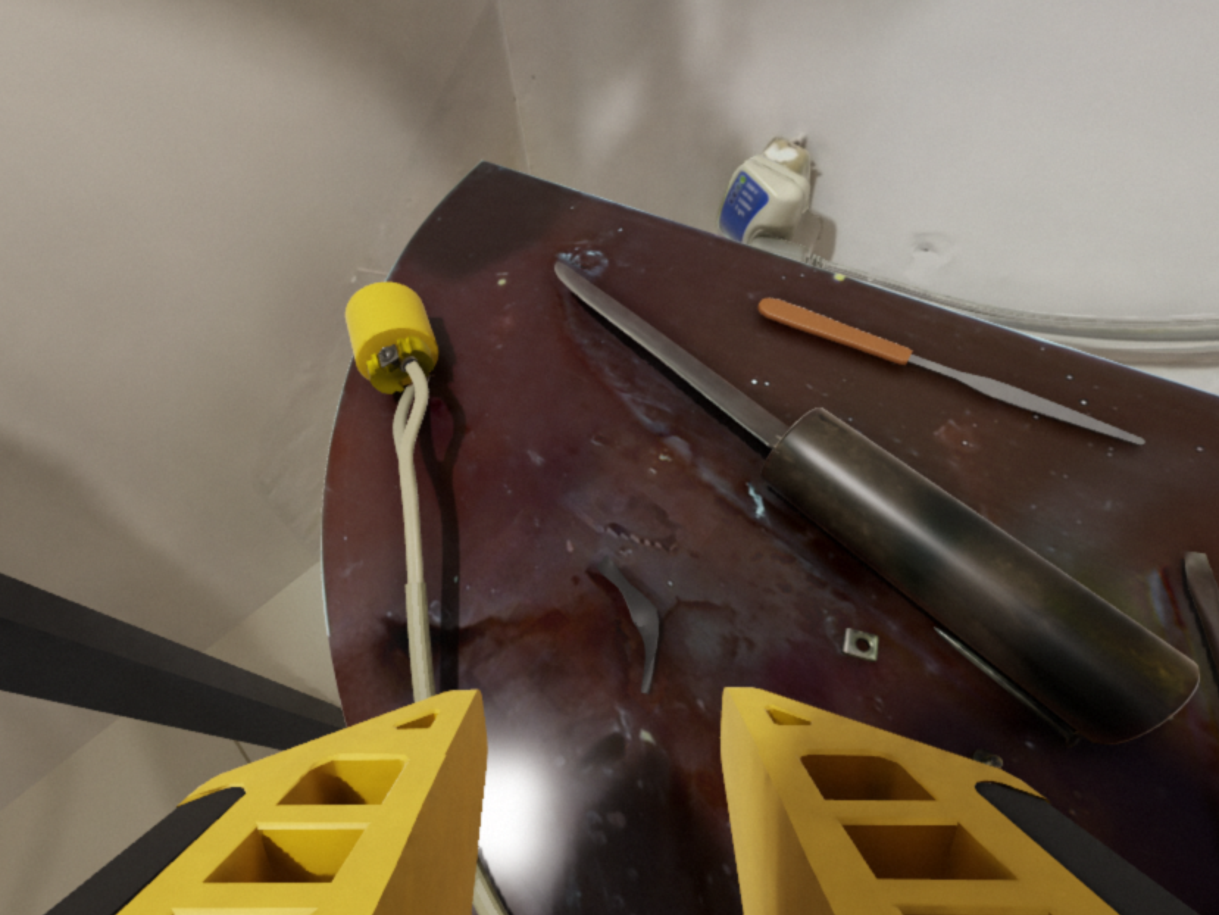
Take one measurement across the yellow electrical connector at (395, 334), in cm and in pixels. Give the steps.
Actual span ≈ 3.0 cm
Edge pixels: (353, 349), (429, 323)
Span in the image = √((429 - 353)² + (349 - 323)²) = 80 px
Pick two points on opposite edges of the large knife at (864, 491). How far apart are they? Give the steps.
Actual span ≈ 2.9 cm
Edge pixels: (833, 537), (891, 454)
Span in the image = √((891 - 833)² + (537 - 454)²) = 101 px
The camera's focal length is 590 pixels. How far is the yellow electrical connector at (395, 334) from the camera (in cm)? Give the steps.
Depth = focal length · actual span / span in the image = 590 · 3.0 / 80 = 22.1 cm
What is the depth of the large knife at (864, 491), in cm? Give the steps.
Depth = focal length · actual span / span in the image = 590 · 2.9 / 101 = 16.9 cm
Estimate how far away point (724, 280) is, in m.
0.26
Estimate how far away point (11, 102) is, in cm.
38.0
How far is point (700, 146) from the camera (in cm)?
50.8
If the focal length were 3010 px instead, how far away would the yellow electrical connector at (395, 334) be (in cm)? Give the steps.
Depth = focal length · actual span / span in the image = 3010 · 3.0 / 80 = 112.9 cm
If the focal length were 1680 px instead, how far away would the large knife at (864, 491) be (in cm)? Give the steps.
Depth = focal length · actual span / span in the image = 1680 · 2.9 / 101 = 48.2 cm
